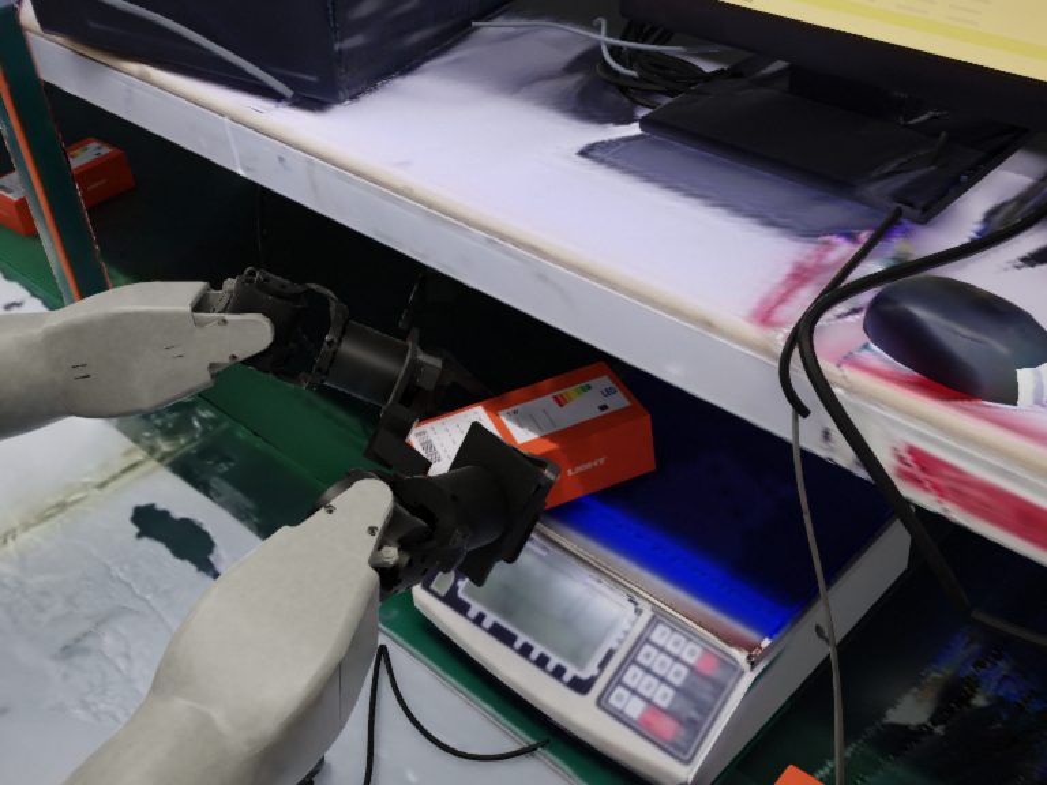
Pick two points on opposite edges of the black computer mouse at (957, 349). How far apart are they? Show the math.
Physical size ≈ 5.5 cm
Opposite edges: (943, 385), (982, 289)
Size in pixels = √((982 − 943)² + (385 − 289)²) = 104 px
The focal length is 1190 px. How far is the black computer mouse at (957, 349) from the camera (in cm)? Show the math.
Depth = focal length × physical size ÷ size in pixels = 1190 × 5.5 ÷ 104 = 62.9 cm
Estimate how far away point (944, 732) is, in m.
0.955
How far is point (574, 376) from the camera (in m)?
1.007
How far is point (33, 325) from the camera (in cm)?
94.0
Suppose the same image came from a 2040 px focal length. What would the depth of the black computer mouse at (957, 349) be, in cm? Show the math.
Depth = focal length × physical size ÷ size in pixels = 2040 × 5.5 ÷ 104 = 107.9 cm
